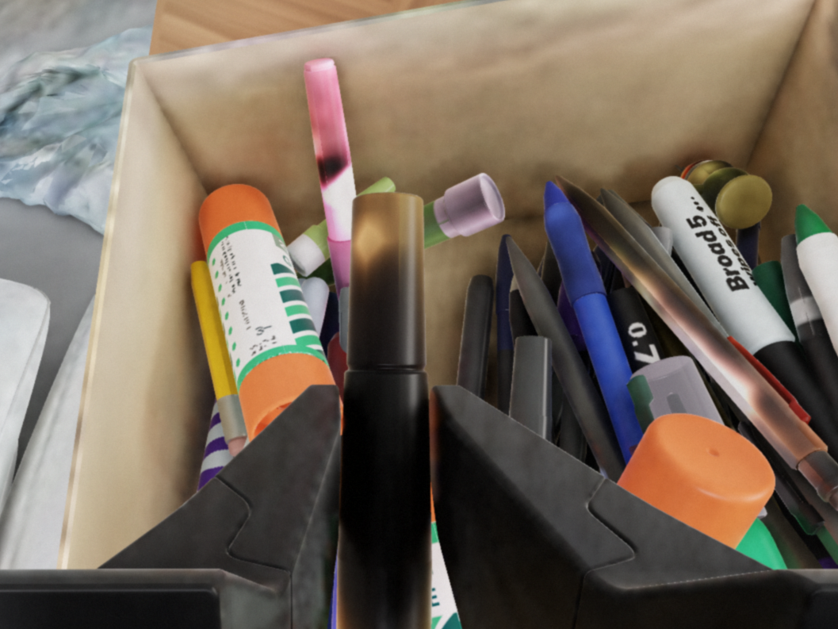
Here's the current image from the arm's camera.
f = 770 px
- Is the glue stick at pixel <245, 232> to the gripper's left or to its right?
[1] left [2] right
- [1] left
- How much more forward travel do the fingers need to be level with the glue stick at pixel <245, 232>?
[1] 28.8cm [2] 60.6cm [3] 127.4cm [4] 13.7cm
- [4] 13.7cm
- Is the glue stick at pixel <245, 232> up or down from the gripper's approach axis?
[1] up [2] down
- [2] down
